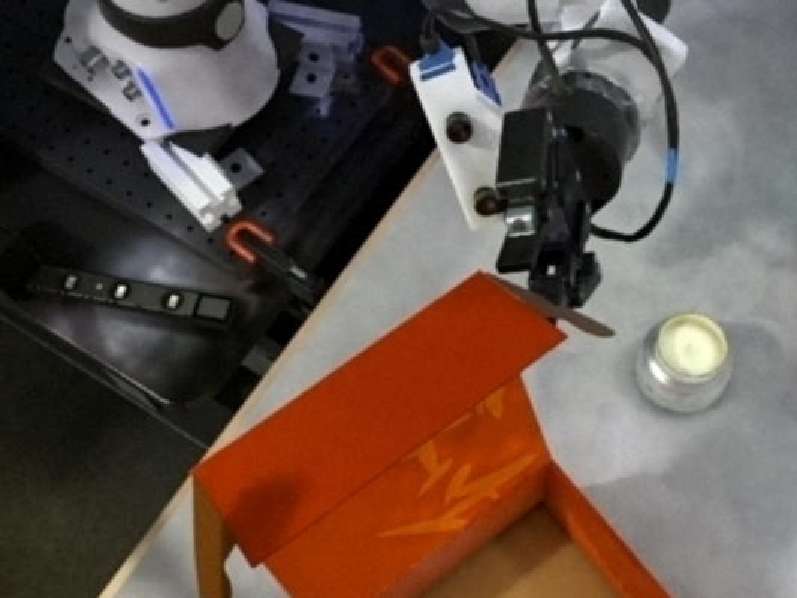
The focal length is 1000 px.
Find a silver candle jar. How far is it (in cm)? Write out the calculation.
Position in the image: (676, 356)
Edge pixels: (661, 407), (707, 316)
Span in the image = √((707 − 661)² + (407 − 316)²) = 102 px
True span ≈ 8.8 cm
Depth = focal length × true span ÷ span in the image = 1000 × 8.8 ÷ 102 = 86.3 cm
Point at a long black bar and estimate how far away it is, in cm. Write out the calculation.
Position in the image: (150, 296)
Edge pixels: (29, 276), (234, 315)
Span in the image = √((234 − 29)² + (315 − 276)²) = 209 px
True span ≈ 20.1 cm
Depth = focal length × true span ÷ span in the image = 1000 × 20.1 ÷ 209 = 96.2 cm
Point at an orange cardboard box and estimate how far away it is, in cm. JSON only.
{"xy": [455, 515], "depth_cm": 72.7}
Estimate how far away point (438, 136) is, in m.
0.707
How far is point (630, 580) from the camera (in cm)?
76.3
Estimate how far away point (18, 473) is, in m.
1.651
